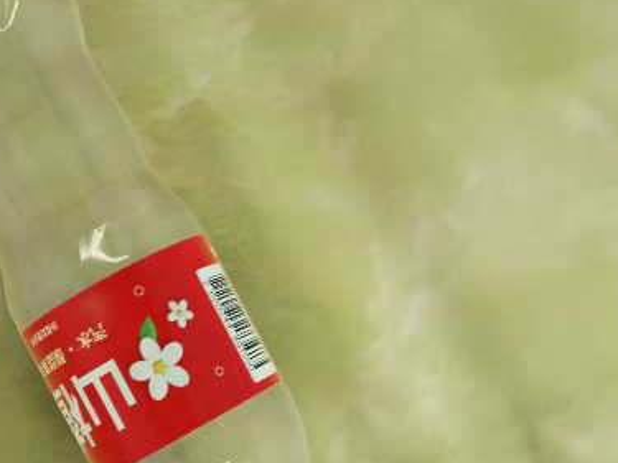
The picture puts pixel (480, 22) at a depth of 19.1 inches.
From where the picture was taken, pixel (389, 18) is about 18.9 inches away.
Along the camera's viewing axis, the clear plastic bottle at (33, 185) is 15.3 inches out.
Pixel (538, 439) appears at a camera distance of 18.1 inches.
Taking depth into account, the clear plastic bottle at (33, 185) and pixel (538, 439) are 7.1 inches apart.
